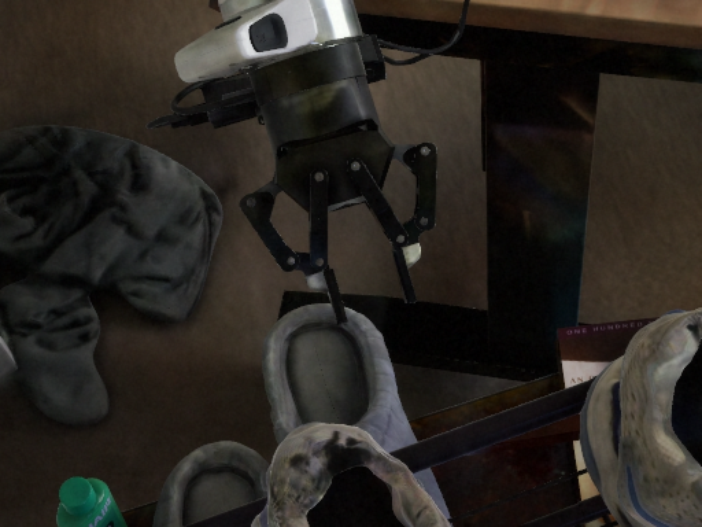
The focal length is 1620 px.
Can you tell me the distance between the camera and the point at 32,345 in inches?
82.64

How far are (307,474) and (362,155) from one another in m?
0.423

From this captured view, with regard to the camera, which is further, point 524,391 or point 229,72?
point 524,391

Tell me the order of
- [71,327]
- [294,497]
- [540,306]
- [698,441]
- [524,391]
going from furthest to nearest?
[71,327] → [540,306] → [524,391] → [698,441] → [294,497]

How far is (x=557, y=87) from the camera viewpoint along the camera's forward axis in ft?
4.680

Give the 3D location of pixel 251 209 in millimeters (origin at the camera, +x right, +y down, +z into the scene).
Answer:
(-66, -36, 1080)

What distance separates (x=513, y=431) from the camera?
0.808 m

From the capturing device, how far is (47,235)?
215.1cm

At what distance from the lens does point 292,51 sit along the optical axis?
1053mm

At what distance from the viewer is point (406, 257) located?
3.586ft

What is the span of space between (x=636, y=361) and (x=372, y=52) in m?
0.497

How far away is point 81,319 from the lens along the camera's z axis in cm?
211.3

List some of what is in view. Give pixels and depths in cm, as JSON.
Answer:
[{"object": "black metal shoe rack", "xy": [516, 423], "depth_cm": 80.6}, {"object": "grey clothing", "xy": [107, 221], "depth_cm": 214.5}]

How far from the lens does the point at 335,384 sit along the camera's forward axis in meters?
1.152

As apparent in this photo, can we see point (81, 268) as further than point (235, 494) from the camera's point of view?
Yes

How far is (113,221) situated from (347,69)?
113.0 cm

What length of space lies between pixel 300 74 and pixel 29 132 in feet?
4.122

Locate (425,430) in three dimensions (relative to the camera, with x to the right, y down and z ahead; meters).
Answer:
(0.053, 0.119, 1.153)
